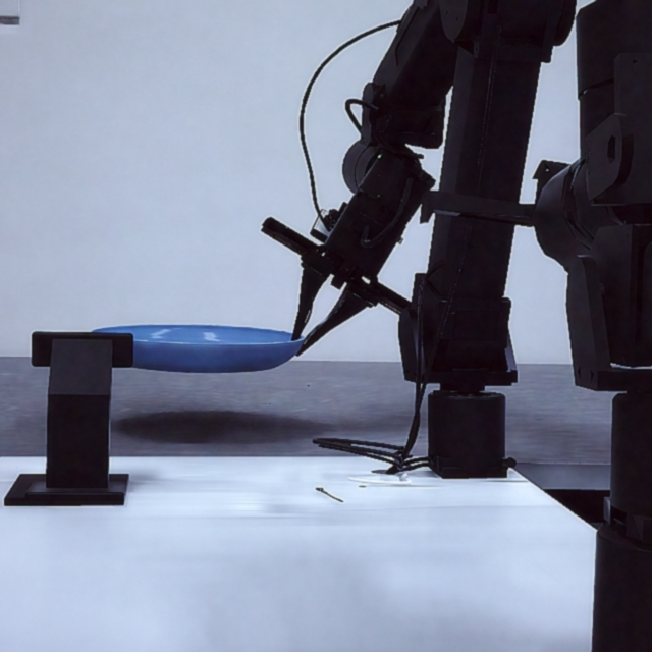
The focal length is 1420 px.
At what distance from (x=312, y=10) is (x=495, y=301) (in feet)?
3.06

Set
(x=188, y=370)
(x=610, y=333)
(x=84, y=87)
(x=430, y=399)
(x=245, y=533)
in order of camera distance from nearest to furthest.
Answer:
1. (x=610, y=333)
2. (x=245, y=533)
3. (x=430, y=399)
4. (x=188, y=370)
5. (x=84, y=87)

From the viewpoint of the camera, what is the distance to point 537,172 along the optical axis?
2.534 feet

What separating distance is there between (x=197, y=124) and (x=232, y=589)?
1.26 metres

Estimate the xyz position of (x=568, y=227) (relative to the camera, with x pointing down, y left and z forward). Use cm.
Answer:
(-5.0, -12.3, 72.0)

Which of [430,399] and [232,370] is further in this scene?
[232,370]

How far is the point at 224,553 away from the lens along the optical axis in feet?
2.71

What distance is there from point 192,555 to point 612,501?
0.950 ft

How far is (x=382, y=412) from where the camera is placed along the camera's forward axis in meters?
1.49

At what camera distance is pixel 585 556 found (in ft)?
2.74

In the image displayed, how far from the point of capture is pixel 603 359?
0.60 meters

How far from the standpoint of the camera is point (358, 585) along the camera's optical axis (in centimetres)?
75.9

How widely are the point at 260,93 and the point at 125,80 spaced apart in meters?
0.18

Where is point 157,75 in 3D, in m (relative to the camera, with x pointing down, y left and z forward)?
(-0.337, 0.227, 1.917)

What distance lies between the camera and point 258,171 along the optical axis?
6.365 ft

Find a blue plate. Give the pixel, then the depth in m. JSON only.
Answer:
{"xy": [233, 347], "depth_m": 1.219}

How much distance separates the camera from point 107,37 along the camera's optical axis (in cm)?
190.7

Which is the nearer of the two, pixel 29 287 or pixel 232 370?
pixel 232 370
